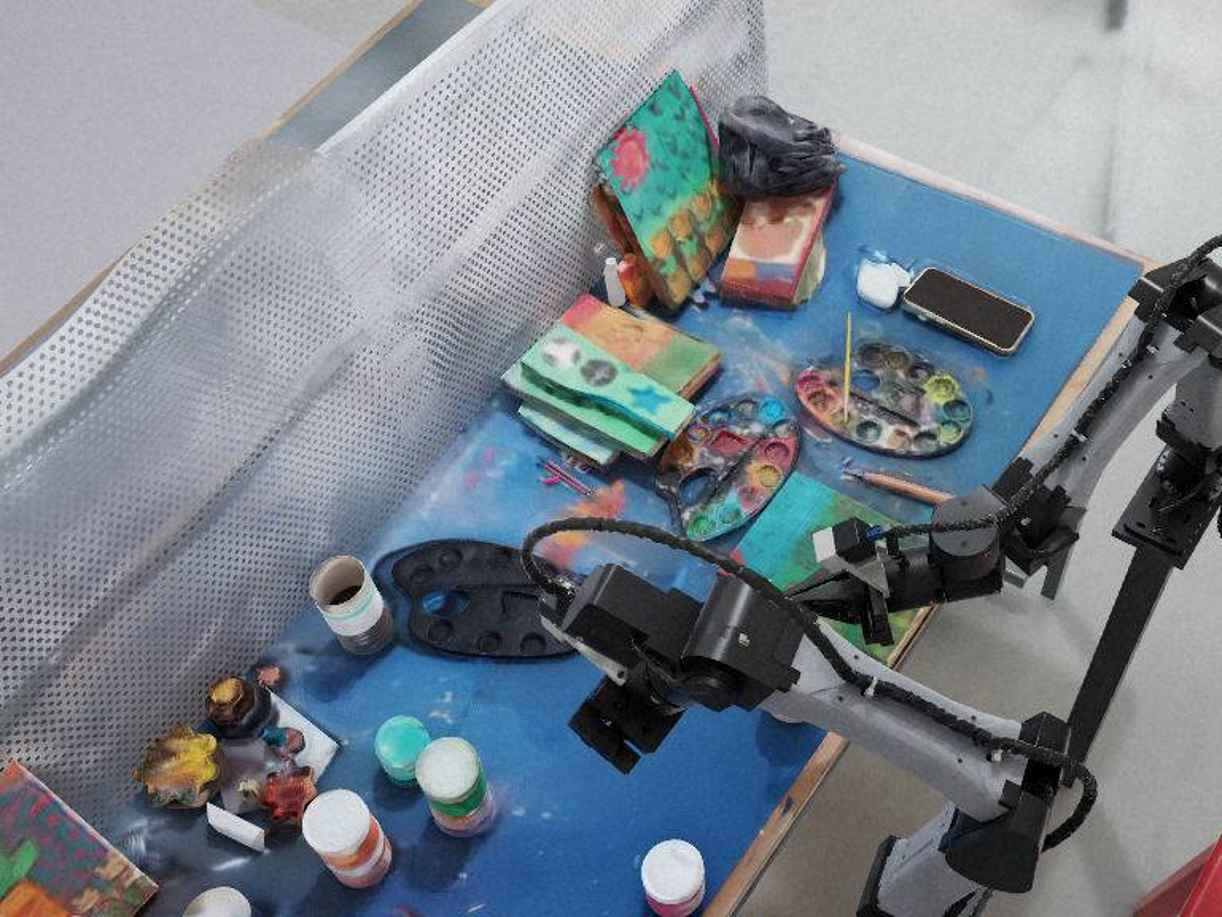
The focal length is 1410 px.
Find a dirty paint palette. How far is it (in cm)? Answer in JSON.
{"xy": [898, 406], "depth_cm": 169.2}
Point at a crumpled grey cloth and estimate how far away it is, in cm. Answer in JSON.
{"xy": [750, 150], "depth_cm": 180.4}
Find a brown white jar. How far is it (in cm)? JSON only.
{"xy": [366, 618], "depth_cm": 153.3}
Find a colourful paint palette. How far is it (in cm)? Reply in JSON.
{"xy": [759, 457], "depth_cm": 167.0}
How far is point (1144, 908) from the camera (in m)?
2.113
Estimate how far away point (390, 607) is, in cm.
161.9
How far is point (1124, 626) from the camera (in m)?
1.859
